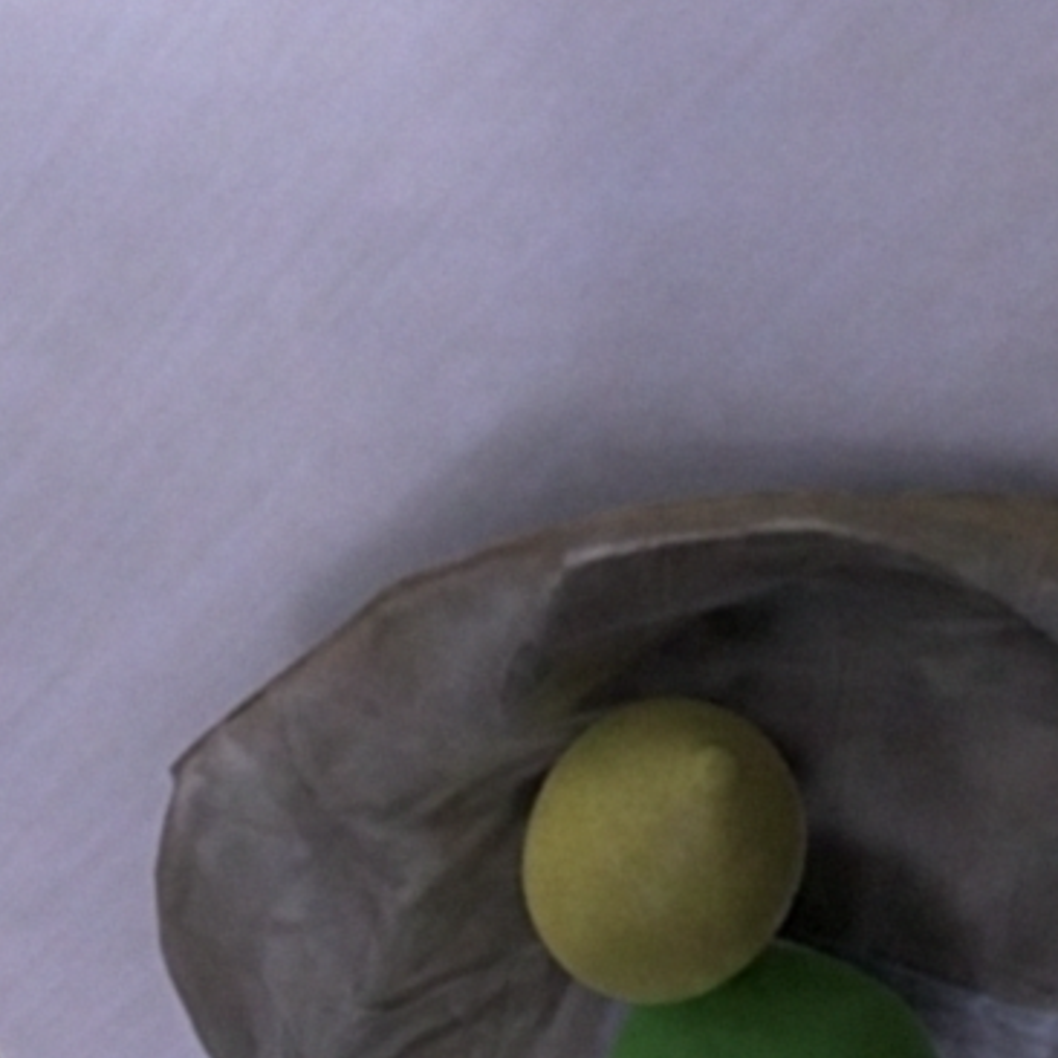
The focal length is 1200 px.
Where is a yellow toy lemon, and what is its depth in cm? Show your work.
Pixel: (698, 871)
Endpoints: (555, 959), (771, 743)
Span in the image = √((771 - 555)² + (959 - 743)²) = 305 px
Real span ≈ 3.5 cm
Depth = focal length · real span / span in the image = 1200 · 3.5 / 305 = 13.8 cm
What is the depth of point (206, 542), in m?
0.169
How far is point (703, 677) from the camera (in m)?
0.149
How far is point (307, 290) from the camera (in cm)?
15.1
